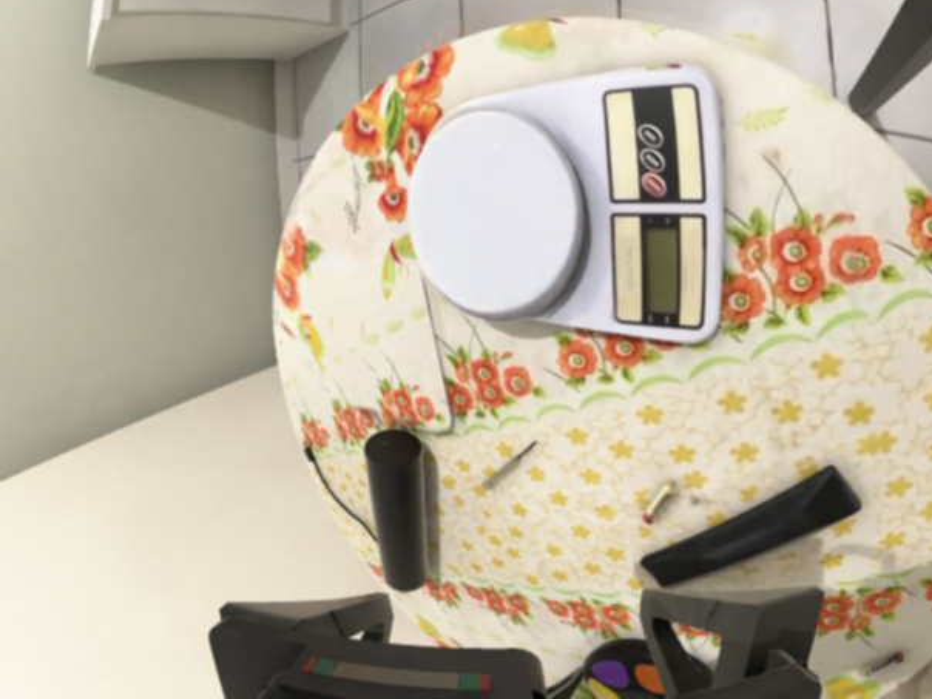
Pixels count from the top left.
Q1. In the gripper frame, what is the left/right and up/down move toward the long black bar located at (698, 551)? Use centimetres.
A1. 13.9 cm right; 4.1 cm down

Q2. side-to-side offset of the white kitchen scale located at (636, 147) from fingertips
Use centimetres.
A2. 7.0 cm right

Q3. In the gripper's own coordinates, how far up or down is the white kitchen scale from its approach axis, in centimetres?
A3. 21.4 cm up

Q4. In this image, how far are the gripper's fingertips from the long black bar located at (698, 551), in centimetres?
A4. around 20.1 cm

